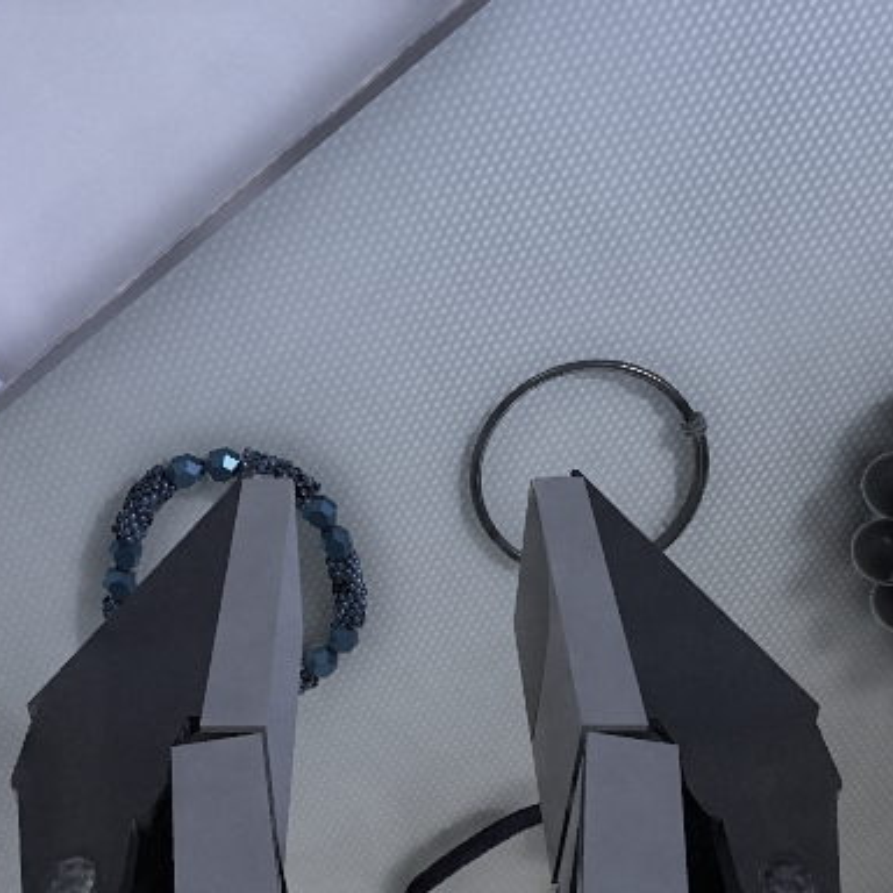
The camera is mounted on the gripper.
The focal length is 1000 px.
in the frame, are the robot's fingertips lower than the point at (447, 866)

No.

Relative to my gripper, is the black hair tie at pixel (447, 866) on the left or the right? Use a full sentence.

With respect to the fingers, the black hair tie at pixel (447, 866) is located on the right.

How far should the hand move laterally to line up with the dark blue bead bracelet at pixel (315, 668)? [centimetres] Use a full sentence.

Taken left-right from the claw, the dark blue bead bracelet at pixel (315, 668) is located 1.8 centimetres left.

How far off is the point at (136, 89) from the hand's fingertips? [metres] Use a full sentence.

The gap between the jaw tips and the point at (136, 89) is about 0.109 metres.

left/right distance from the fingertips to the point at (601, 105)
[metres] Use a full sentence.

The left/right gap between the gripper fingers and the point at (601, 105) measures 0.038 metres right.

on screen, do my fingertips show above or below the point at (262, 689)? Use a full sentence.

In the camera image, the fingertips are above the point at (262, 689).

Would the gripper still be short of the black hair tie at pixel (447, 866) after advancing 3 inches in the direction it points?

no

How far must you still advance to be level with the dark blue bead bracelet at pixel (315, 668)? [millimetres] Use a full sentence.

Depth-wise, along the approach, the dark blue bead bracelet at pixel (315, 668) lies in front of the fingers by 56 millimetres.

